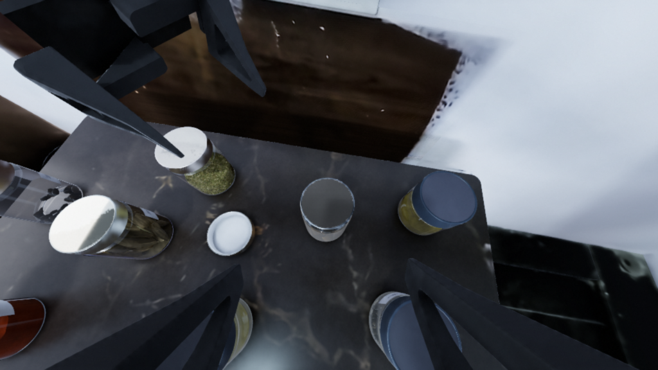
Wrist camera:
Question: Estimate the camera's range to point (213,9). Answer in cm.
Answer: 15.3 centimetres.

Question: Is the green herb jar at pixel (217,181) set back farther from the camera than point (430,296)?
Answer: Yes.

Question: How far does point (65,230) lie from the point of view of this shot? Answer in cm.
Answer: 25.7 centimetres.

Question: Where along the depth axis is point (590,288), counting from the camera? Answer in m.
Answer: 1.053 metres.

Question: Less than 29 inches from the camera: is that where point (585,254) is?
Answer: No.

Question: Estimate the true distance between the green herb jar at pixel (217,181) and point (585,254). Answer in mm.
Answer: 1763 millimetres.

